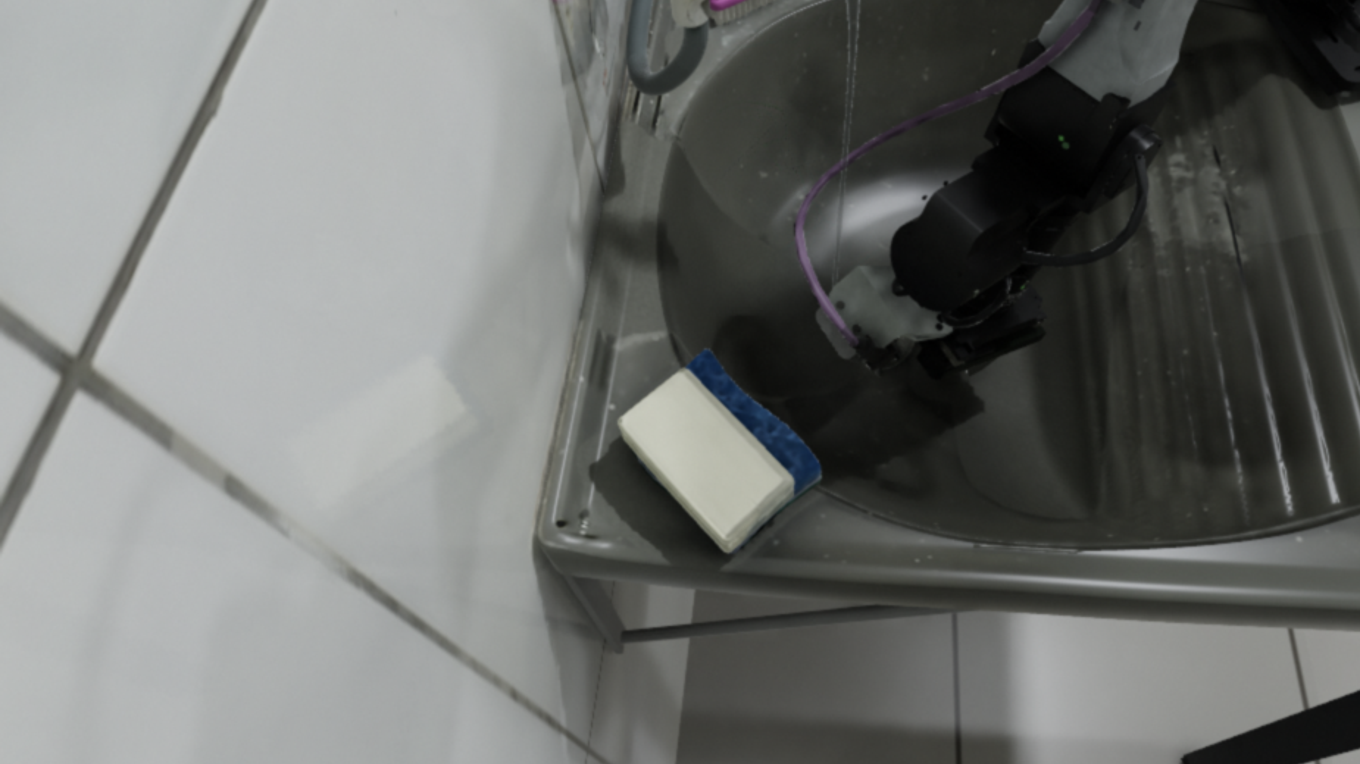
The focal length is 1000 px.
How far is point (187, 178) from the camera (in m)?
0.233
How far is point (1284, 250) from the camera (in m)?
0.681
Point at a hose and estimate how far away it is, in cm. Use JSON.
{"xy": [647, 85], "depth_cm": 62.1}
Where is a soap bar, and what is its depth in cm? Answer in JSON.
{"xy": [728, 473], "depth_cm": 53.1}
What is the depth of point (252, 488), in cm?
26.8
